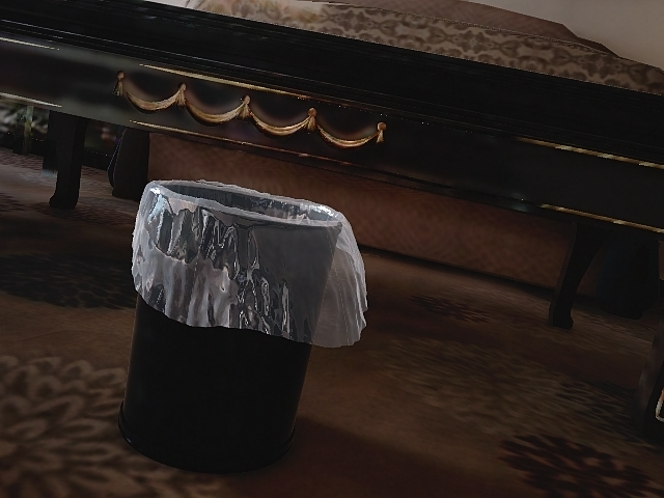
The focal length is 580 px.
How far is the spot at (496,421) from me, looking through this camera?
861 mm.
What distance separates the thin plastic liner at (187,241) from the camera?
537 mm.
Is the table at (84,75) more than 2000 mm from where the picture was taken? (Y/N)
N.
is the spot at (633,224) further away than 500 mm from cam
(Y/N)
Y.
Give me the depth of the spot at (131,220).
1850 mm.
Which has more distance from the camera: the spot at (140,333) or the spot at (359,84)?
The spot at (359,84).
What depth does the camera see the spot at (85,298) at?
1025 mm.
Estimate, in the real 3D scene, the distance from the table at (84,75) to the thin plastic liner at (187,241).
611 mm.
